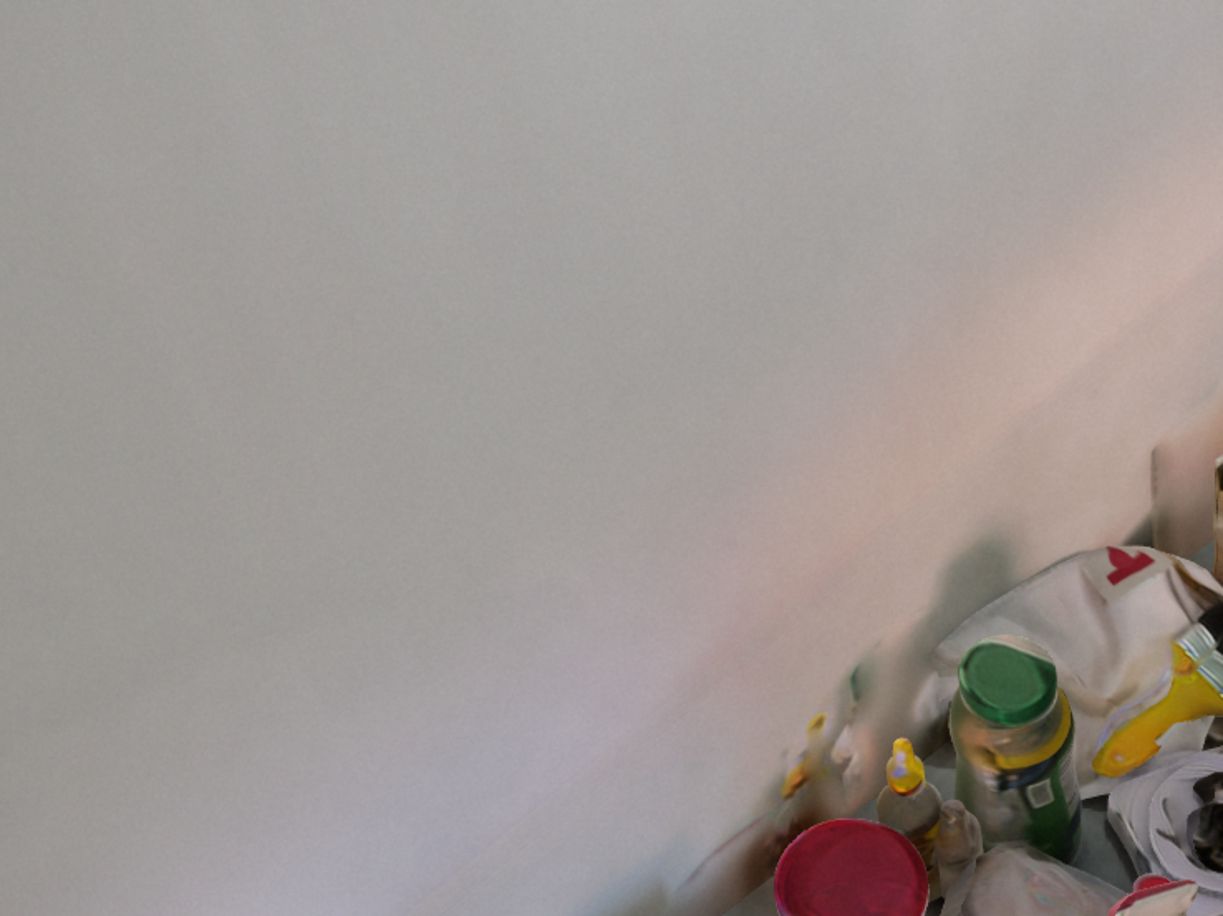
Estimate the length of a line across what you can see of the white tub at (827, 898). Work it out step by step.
Actual span: about 13.2 cm
Edge pixels: (773, 894), (926, 908)
Span in pixels = sqrt((926 - 773)^2 + (908 - 894)^2) = 154 px
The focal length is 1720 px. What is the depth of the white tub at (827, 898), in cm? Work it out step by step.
Depth = focal length * actual span / span in pixels = 1720 * 13.2 / 154 = 147.4 cm
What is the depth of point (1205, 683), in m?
1.695
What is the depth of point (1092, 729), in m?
1.665
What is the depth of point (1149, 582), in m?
1.759
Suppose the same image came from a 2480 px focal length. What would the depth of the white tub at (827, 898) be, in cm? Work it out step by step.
Depth = focal length * actual span / span in pixels = 2480 * 13.2 / 154 = 212.6 cm
